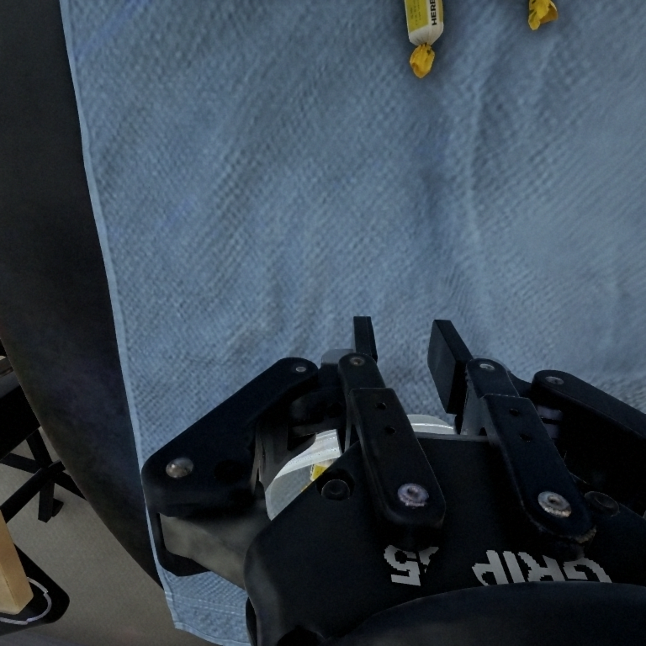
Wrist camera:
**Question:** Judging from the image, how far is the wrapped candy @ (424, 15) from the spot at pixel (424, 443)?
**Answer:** 18.7 cm.

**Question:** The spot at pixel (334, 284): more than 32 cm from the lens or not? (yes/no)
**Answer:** No.

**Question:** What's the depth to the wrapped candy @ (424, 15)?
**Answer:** 17.9 cm.

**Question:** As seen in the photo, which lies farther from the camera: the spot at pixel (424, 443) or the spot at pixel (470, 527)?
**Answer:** The spot at pixel (424, 443).

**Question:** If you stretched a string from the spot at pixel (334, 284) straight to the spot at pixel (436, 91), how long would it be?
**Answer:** 11.8 cm.

